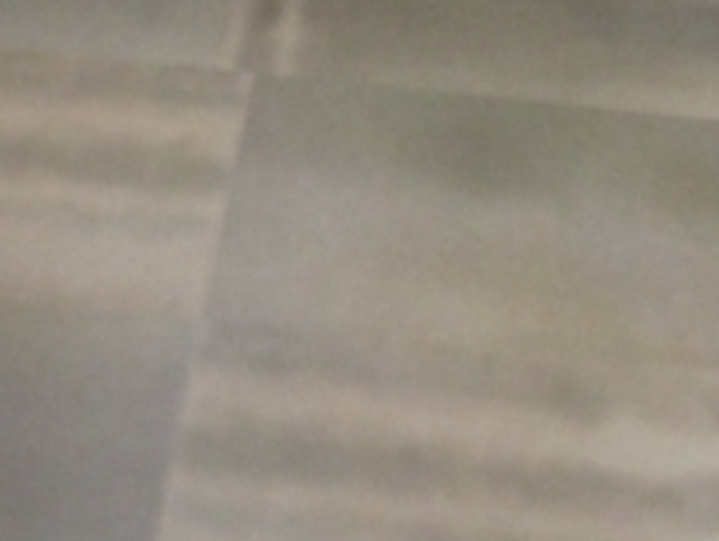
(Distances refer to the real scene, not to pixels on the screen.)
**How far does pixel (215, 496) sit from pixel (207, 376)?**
51 mm

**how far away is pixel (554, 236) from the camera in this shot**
646 mm

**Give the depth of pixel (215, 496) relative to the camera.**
603 mm

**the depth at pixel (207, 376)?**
626 mm

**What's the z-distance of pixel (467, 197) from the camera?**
657 mm

